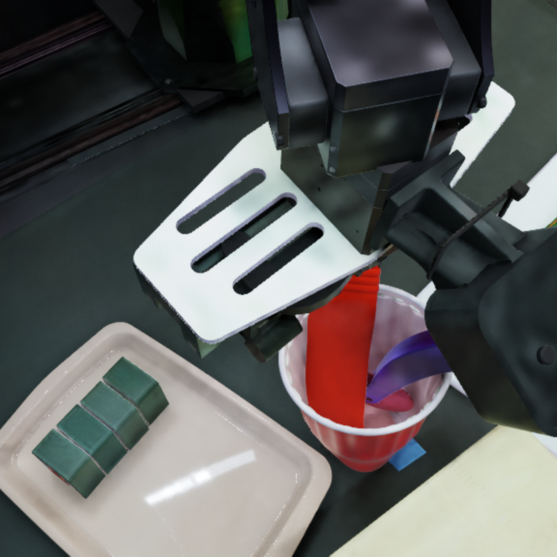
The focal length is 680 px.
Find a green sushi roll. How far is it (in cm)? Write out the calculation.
Location: (75, 423)
Edges: (67, 414), (118, 461)
Size in the image = sqrt((118 - 67)^2 + (461 - 414)^2) = 69 px
Actual size: about 5.0 cm
Depth = focal length * actual size / size in the image = 680 * 5.0 / 69 = 49.3 cm
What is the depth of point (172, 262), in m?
0.224
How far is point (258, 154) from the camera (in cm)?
24.5
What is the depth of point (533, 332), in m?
0.184
